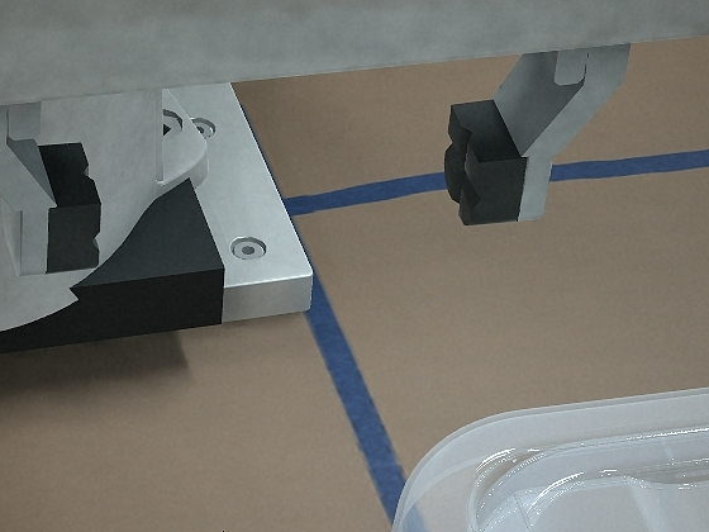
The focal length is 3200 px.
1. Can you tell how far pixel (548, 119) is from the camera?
580mm
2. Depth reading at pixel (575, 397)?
1018mm
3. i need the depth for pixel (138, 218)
1006mm
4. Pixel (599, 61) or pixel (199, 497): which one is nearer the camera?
Pixel (599, 61)
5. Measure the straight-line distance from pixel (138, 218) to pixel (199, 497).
94mm
